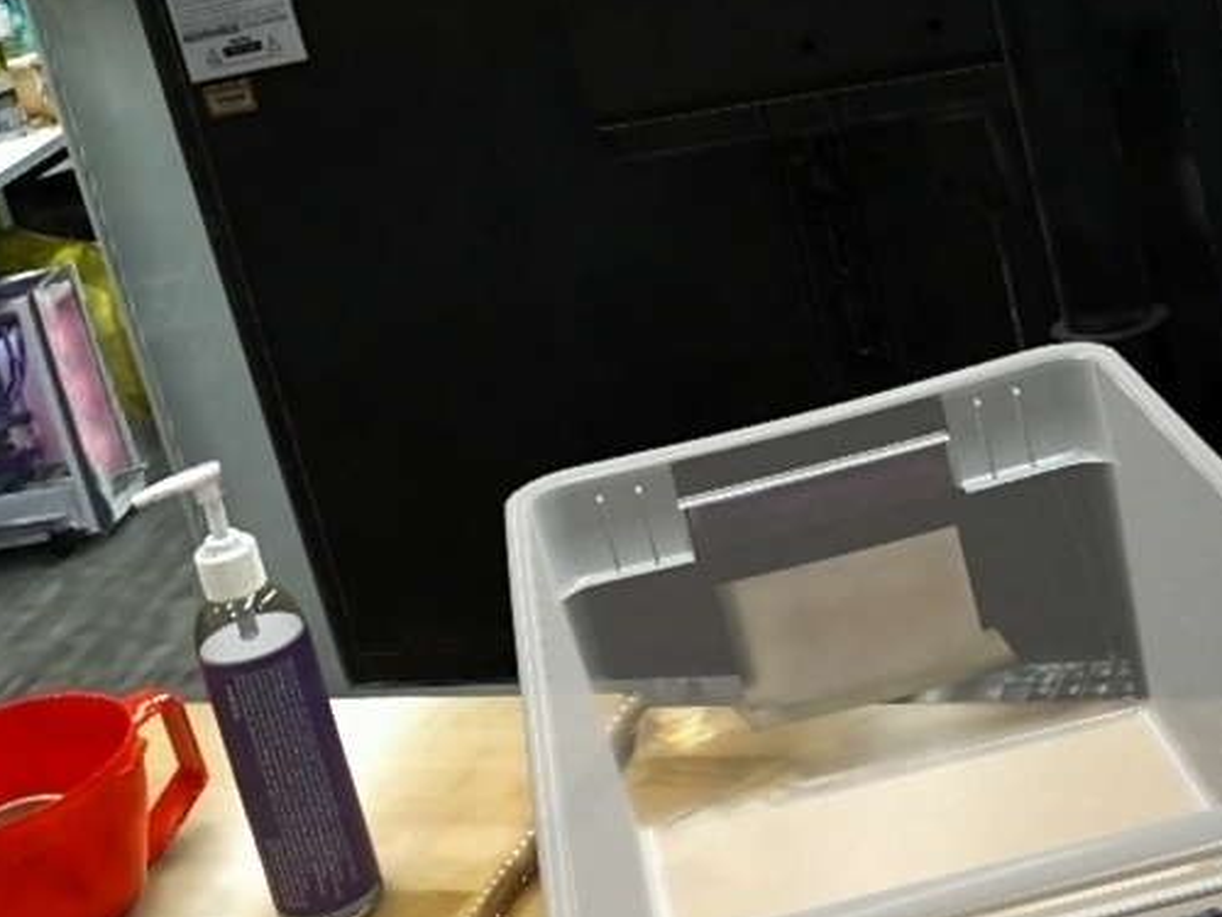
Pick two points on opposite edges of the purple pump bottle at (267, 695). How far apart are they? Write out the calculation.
True span ≈ 4.8 cm
Edges: (215, 714), (322, 677)
Span in the image = √((322 − 215)² + (714 − 677)²) = 113 px
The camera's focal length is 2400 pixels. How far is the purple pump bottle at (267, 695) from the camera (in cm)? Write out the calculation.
Depth = focal length × true span / span in the image = 2400 × 4.8 / 113 = 101.9 cm
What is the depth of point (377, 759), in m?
1.194
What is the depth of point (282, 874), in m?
1.038
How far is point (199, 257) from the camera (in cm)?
277.0
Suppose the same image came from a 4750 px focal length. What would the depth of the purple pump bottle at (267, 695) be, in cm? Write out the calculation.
Depth = focal length × true span / span in the image = 4750 × 4.8 / 113 = 201.8 cm
